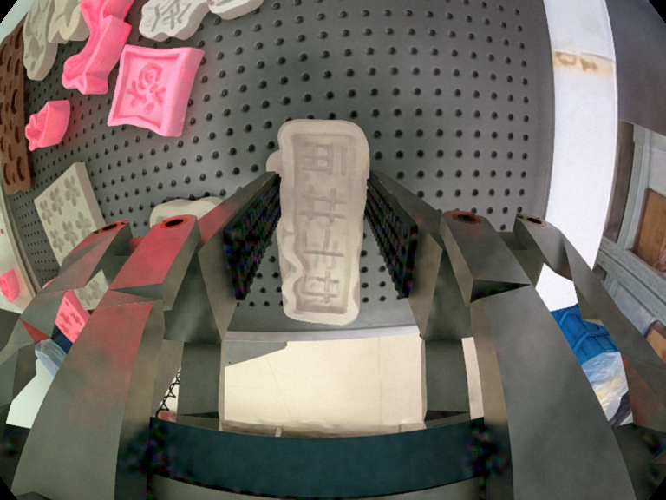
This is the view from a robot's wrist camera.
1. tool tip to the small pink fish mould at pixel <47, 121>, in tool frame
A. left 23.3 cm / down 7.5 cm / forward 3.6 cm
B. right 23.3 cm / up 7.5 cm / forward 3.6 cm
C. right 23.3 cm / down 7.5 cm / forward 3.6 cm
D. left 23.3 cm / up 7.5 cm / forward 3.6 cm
D
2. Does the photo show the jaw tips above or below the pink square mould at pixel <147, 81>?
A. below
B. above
A
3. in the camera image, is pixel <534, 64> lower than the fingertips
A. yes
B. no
B
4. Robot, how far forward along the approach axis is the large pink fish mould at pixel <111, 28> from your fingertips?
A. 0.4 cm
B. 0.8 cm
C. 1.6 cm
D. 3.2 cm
D
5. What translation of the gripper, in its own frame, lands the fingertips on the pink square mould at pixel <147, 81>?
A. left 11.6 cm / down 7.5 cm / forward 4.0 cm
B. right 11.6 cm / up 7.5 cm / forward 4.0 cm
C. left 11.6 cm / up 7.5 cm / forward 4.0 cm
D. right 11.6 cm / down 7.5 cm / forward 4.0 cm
C
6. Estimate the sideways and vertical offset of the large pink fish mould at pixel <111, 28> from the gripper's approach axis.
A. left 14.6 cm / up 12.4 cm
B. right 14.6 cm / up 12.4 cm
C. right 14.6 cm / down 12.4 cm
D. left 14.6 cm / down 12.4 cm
A
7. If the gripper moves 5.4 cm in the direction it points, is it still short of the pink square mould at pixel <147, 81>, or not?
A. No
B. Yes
A
